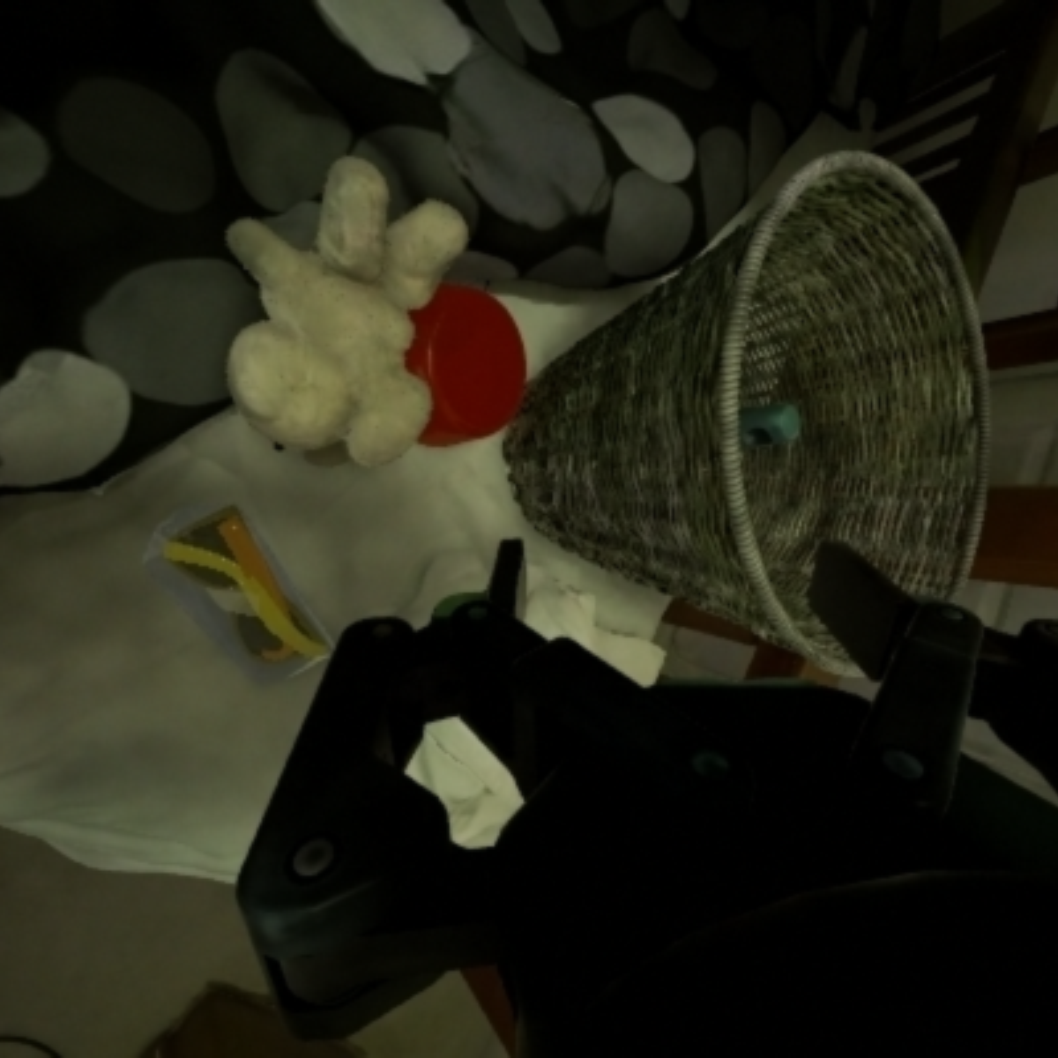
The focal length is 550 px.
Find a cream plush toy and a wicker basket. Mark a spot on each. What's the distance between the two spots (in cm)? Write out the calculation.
Cream plush toy: at (316, 366), depth ≈ 31.2 cm
Wicker basket: at (691, 382), depth ≈ 24.7 cm
Gap across the image ≈ 20.1 cm
Depth gap = 31.2 - 24.7 = 6.5 cm
Distance = √(gap across the image² + depth gap²) = √(20.1² + 6.5²) = 21.1 cm
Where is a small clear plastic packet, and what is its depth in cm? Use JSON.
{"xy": [215, 543], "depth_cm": 30.3}
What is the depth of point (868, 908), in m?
0.038
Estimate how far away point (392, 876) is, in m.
0.064
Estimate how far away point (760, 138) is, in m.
0.500
